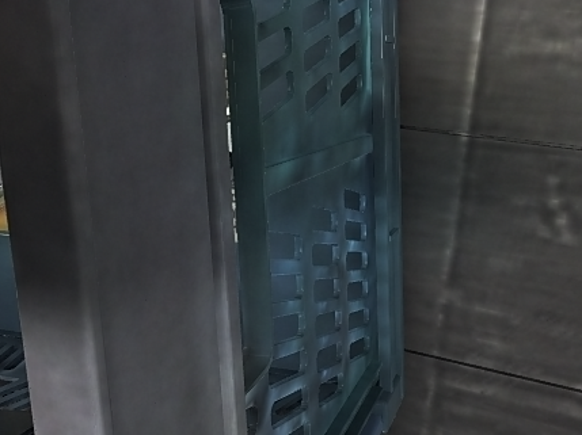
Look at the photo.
<question>alignment move for point (296, 354), in cm?</question>
<answer>The alignment correction needed for point (296, 354) in the gripper's own frame is 5.0 cm right and 5.8 cm down.</answer>
